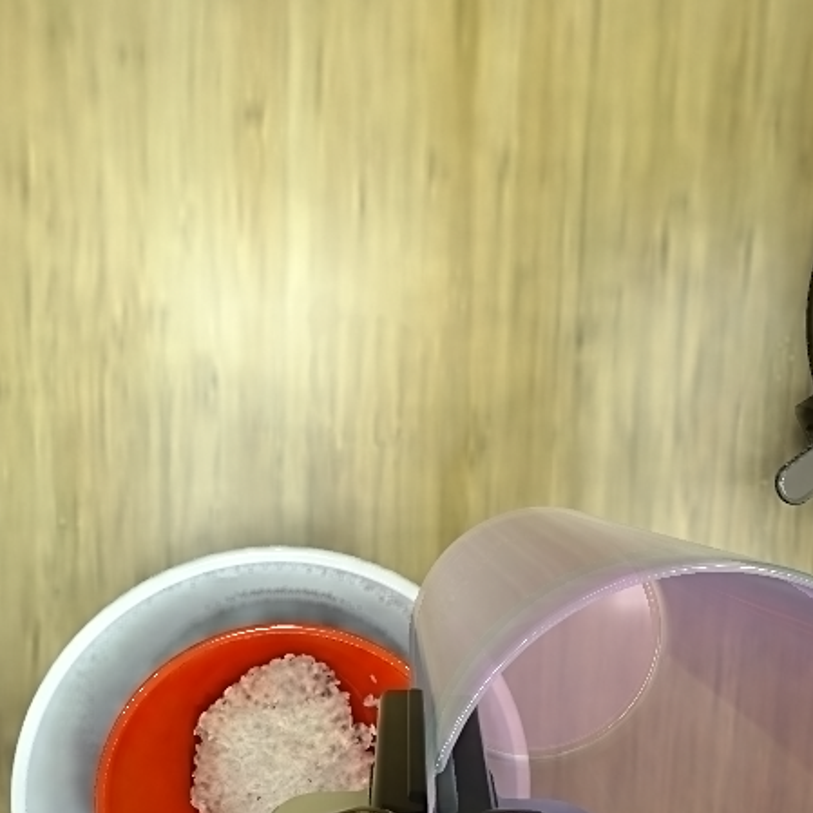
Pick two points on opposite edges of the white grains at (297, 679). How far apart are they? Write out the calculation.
Real size ≈ 1.9 cm
Opposite edges: (275, 692), (325, 664)
Apparent size = √((325 - 275)² + (692 - 664)²) = 57 px
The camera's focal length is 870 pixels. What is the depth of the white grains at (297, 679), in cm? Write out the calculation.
Distance = focal length · real size / apparent size = 870 · 1.9 / 57 = 29.0 cm
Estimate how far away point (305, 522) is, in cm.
30.6
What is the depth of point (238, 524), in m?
0.30
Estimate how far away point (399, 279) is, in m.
0.30
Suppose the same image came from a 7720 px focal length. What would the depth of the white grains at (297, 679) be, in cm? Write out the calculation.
Distance = focal length · real size / apparent size = 7720 · 1.9 / 57 = 257.3 cm
